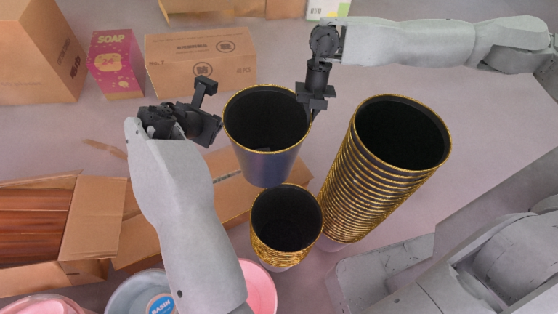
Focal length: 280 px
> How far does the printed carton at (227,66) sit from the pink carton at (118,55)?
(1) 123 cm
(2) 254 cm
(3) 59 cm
(3)
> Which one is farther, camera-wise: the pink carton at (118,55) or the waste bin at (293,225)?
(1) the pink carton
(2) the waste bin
(1)
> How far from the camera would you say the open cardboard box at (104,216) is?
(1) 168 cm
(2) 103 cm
(2)
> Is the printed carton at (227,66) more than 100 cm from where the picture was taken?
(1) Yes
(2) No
(1)
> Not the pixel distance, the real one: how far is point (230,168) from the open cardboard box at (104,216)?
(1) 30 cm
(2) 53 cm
(2)
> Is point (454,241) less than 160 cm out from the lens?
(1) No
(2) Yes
(2)
